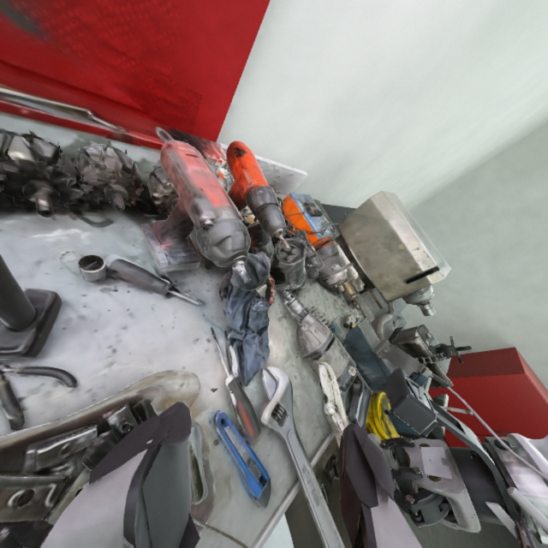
What is the Euclidean distance between the surface at 157,26 and the dark blue rag at 249,336? -> about 0.521 m
Between the dark blue rag at 249,336 and the surface at 291,204, which is further from where the shot was taken? -> the surface at 291,204
Find the depth of the alternator rotor at 36,161. -> about 0.257 m
What distance separates the grey machine housing at 398,247 from the camera? -> about 0.600 m
How far does the camera sit from the grey starter motor at 331,273? -> about 0.586 m
Can you tell if the surface at 274,498 is more than 0.18 m away from the camera? Yes or no? -> yes
distance from camera to the surface at 372,265? -> about 0.661 m
